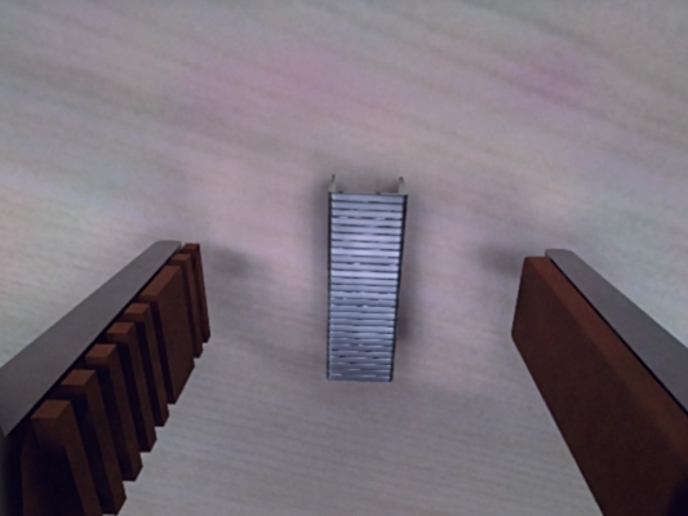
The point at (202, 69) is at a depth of seven centimetres.
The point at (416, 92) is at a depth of seven centimetres.
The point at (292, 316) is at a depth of nine centimetres.
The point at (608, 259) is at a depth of eight centimetres.
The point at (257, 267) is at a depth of nine centimetres.
